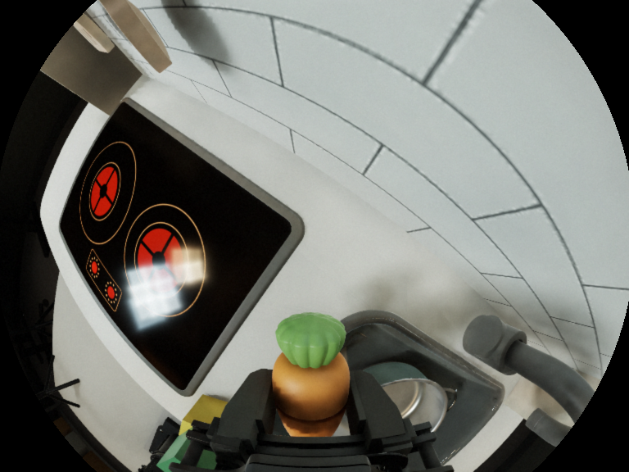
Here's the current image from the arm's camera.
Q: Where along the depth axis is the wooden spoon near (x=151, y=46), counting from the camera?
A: The depth is 4.6 centimetres.
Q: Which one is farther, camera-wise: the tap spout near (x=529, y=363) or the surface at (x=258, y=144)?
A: The surface at (x=258, y=144) is further away.
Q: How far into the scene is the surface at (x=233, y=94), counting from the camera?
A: 11.2 centimetres from the camera.
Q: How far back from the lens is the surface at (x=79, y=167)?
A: About 15.4 centimetres.
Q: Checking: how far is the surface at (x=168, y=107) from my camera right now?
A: Around 15.7 centimetres.
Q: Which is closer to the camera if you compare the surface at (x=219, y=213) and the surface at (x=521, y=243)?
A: Looks like the surface at (x=521, y=243).
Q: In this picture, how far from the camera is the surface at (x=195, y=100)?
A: Around 15.7 centimetres.
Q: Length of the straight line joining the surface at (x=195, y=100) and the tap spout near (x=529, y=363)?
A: My estimate is 32.9 centimetres.
